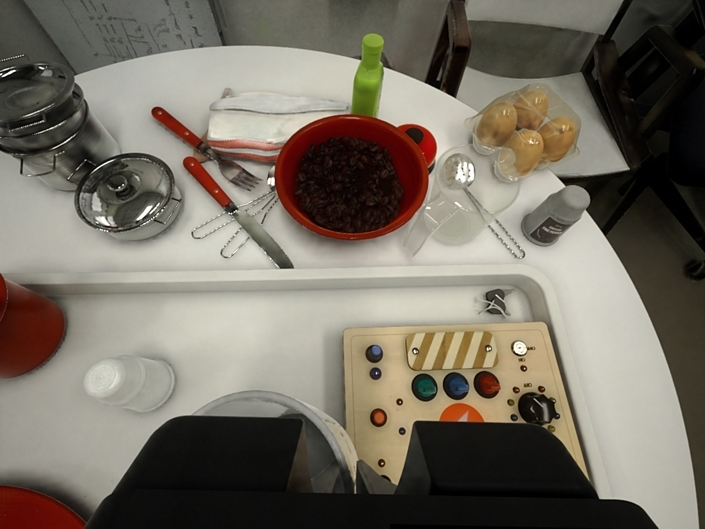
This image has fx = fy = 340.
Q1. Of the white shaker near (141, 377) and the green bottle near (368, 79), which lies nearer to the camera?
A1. white shaker

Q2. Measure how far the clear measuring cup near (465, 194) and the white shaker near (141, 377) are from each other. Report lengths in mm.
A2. 370

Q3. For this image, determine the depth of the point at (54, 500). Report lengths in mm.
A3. 258

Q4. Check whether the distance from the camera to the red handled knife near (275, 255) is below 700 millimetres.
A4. Yes

